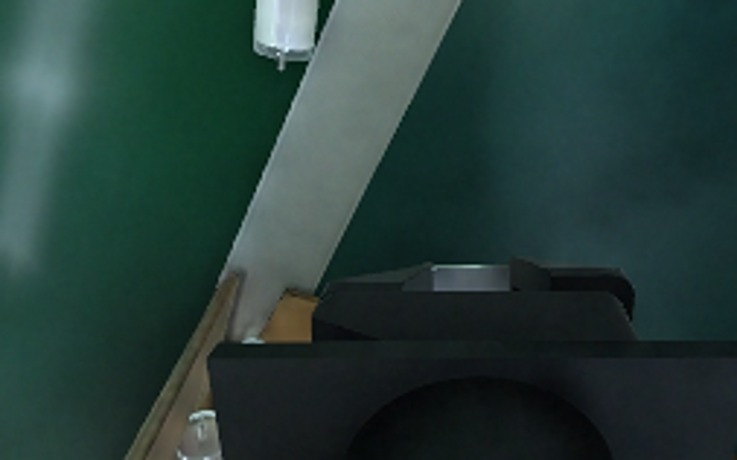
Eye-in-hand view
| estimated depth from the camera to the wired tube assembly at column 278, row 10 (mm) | 198 |
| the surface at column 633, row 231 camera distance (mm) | 239 |
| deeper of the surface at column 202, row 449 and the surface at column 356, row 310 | surface at column 202, row 449 |
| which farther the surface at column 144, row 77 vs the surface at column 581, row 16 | surface at column 144, row 77 |
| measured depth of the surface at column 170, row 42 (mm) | 231 |
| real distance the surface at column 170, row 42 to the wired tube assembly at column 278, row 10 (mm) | 55 |
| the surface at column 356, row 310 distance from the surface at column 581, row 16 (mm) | 142 |
